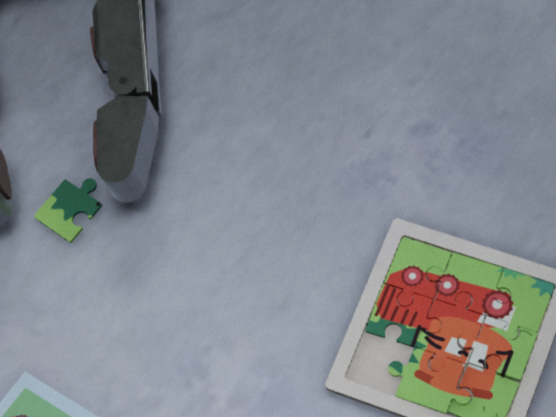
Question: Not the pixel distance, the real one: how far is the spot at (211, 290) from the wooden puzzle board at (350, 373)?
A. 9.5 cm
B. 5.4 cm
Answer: A

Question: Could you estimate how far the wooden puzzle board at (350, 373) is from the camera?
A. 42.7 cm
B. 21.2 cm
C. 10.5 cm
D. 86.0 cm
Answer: D

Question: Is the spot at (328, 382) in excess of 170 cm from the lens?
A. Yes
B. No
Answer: B

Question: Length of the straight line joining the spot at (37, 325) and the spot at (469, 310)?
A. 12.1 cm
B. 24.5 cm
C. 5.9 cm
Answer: B

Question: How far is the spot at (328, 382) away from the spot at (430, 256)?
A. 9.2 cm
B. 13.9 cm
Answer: A

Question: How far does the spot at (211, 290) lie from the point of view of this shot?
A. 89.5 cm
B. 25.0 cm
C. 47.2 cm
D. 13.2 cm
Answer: A

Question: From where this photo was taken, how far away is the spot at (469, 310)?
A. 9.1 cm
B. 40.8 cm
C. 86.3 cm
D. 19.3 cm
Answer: C

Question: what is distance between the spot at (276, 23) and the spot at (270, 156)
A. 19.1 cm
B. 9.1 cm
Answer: B

